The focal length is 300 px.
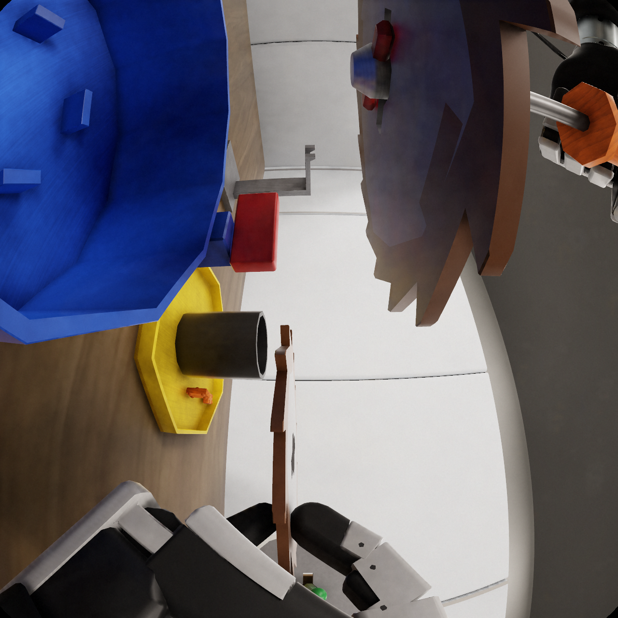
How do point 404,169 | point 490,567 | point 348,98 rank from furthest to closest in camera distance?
1. point 348,98
2. point 490,567
3. point 404,169

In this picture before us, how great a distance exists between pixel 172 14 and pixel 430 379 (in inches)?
20.98

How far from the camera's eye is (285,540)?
78 mm

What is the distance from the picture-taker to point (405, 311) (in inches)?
20.55

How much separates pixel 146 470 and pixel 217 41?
293 millimetres

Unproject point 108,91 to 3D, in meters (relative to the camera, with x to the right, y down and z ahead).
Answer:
(-0.122, -0.133, 0.116)

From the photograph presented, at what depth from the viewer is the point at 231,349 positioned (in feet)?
0.808

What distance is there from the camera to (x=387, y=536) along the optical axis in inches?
12.77

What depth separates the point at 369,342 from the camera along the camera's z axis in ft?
1.612

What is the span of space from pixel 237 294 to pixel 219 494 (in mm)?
322

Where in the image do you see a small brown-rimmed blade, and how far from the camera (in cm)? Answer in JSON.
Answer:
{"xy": [284, 364], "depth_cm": 10.8}

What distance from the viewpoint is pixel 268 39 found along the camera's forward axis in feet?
1.510

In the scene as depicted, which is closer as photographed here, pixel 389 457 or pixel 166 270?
pixel 166 270

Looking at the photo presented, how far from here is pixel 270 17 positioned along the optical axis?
1.352 ft

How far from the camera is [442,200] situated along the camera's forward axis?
0.149 ft

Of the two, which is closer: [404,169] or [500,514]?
[404,169]

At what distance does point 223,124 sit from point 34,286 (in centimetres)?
12.8

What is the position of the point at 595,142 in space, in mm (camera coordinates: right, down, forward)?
(115, -67, 64)
